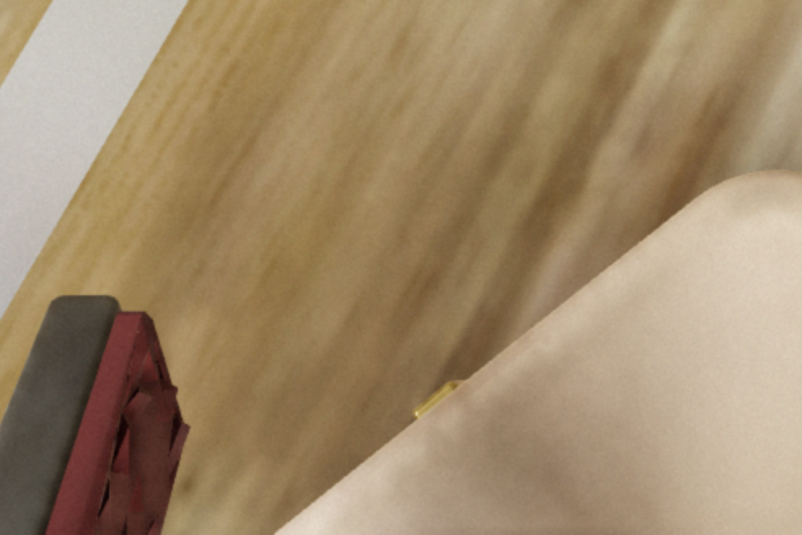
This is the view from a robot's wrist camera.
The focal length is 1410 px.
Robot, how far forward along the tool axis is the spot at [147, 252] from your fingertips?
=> 56 mm
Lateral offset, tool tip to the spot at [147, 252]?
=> left: 69 mm
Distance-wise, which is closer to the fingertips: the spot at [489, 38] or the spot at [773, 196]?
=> the spot at [773, 196]
